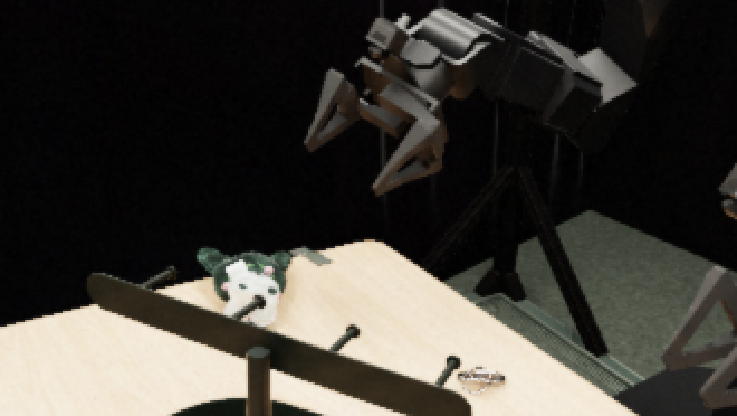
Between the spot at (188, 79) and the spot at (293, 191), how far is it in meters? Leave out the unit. 0.34
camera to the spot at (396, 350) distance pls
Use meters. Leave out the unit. 0.75
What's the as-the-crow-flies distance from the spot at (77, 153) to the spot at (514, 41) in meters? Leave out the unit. 1.16
